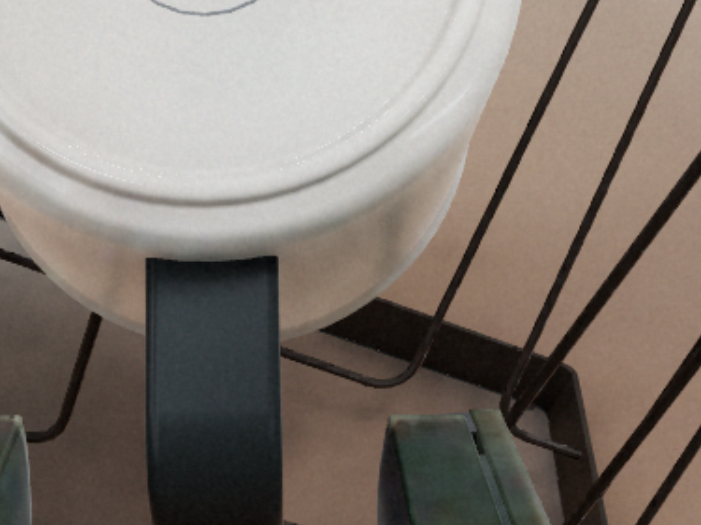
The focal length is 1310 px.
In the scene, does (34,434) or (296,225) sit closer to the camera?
(296,225)

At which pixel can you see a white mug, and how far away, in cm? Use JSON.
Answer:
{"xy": [305, 58], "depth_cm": 16.5}

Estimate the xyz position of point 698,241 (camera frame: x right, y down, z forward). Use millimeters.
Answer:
(131, -8, 506)

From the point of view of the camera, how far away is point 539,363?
0.358 m

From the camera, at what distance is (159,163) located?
16.1 cm

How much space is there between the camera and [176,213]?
0.160 m

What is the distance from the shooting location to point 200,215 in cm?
16.0

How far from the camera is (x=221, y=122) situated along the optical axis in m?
0.163

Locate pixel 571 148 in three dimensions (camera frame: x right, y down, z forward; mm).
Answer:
(88, -46, 536)

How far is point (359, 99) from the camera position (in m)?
0.164

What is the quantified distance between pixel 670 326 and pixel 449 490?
293 mm

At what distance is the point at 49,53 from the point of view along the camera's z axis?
163 millimetres

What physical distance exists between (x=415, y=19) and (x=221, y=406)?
0.055 metres

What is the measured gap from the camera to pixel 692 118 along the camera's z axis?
62.4 cm

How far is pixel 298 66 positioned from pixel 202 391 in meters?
0.043

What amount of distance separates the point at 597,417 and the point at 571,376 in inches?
1.01
